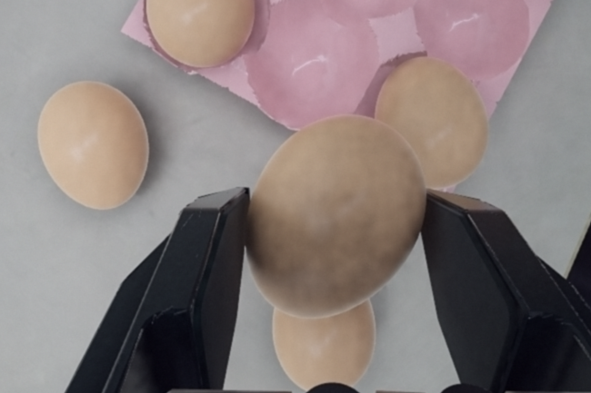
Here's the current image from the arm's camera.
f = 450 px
Looking at the loose brown egg at (320,191), how wide is it? about 0.04 metres
I'm trying to figure out if the brown egg at (105,131) or the loose brown egg at (320,191) is closer to the camera. Which? the loose brown egg
